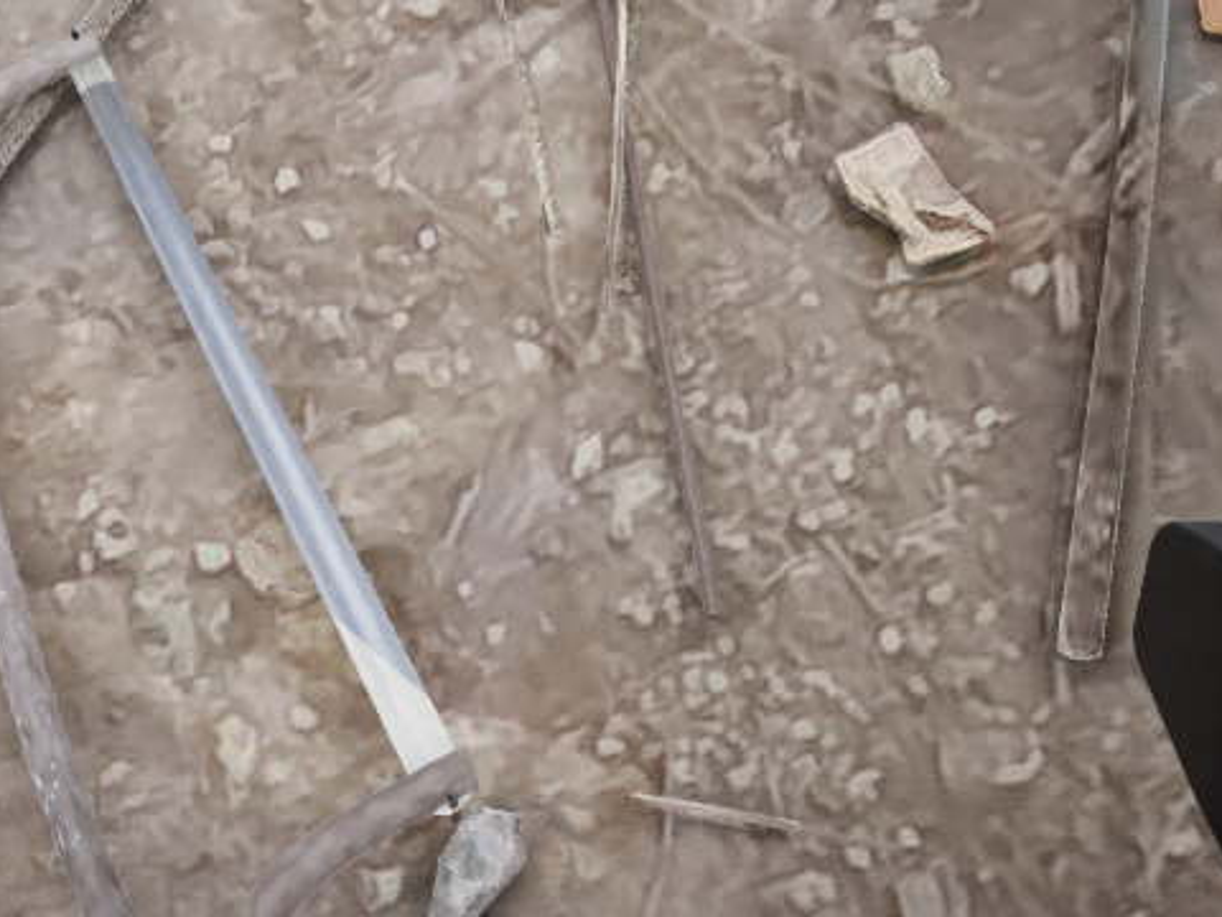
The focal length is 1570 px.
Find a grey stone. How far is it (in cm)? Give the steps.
Location: (474, 854)
Endpoints: (445, 848), (505, 886)
Span in the image = √((505 − 445)² + (886 − 848)²) = 71 px
True span ≈ 1.8 cm
Depth = focal length × true span ÷ span in the image = 1570 × 1.8 ÷ 71 = 39.8 cm
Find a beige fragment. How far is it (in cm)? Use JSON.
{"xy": [892, 192], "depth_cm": 51.4}
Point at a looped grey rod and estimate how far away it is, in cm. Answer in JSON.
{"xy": [418, 798], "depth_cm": 35.4}
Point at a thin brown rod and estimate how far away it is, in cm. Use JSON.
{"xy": [670, 388], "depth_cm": 48.1}
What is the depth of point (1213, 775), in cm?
10.2
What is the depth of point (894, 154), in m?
0.52
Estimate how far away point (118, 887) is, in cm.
34.8
